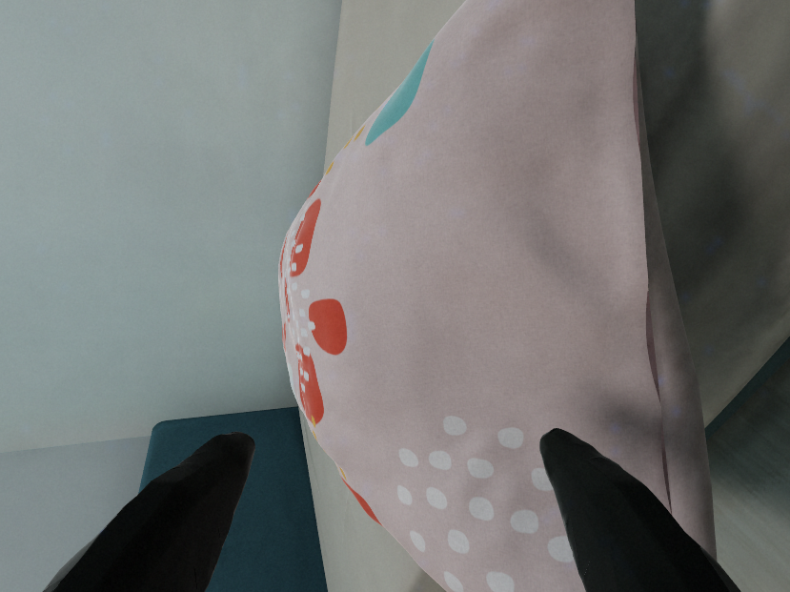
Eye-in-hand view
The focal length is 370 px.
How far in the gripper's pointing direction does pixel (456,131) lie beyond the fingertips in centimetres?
Approximately 11.2 cm
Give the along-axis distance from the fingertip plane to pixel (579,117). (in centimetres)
Approximately 9.6 cm
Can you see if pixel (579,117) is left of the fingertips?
No
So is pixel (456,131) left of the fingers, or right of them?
Right
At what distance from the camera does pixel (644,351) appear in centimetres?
Approximately 18.3 cm
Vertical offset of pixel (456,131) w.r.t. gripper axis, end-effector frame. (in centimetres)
Up by 9.0 cm
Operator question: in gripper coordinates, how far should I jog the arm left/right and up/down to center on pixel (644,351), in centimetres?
Right by 11.9 cm and down by 1.1 cm
